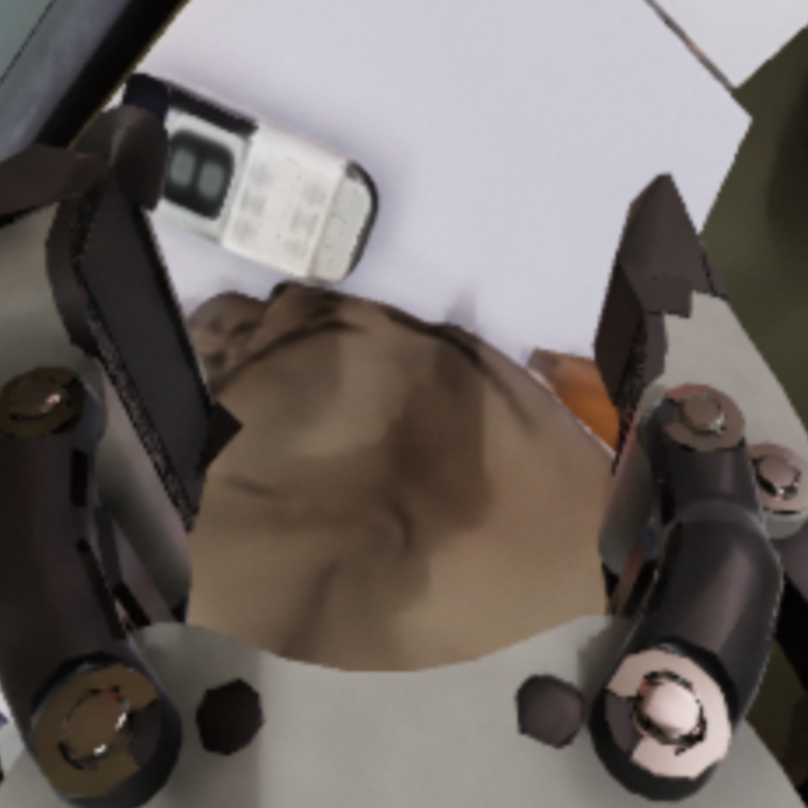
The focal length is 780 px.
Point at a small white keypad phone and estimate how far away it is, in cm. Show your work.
Position in the image: (215, 162)
Edge pixels: (211, 240), (267, 119)
Apparent size = √((267 − 211)² + (240 − 119)²) = 133 px
True size ≈ 4.7 cm
Depth = focal length × true size / apparent size = 780 × 4.7 / 133 = 27.6 cm
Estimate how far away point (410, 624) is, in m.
0.32
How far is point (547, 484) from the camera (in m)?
0.29
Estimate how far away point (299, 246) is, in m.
0.27
